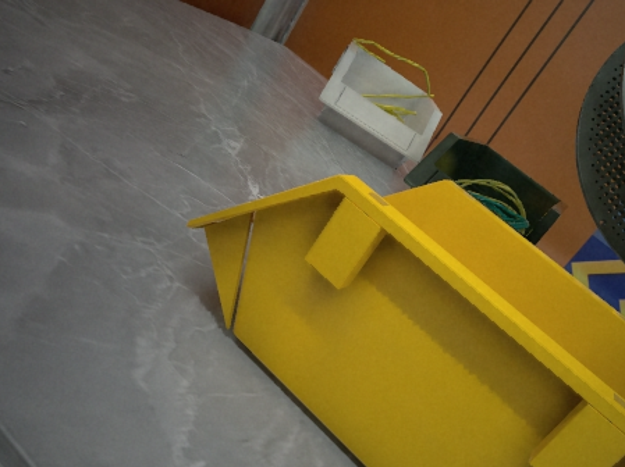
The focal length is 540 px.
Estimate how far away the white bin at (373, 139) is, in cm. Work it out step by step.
True size ≈ 12.1 cm
Edge pixels: (330, 78), (428, 141)
Apparent size = √((428 - 330)² + (141 - 78)²) = 117 px
Distance from the camera = focal length × true size / apparent size = 540 × 12.1 / 117 = 55.8 cm
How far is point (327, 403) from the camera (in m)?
0.191
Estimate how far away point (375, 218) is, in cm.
16.5
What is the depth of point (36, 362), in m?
0.152
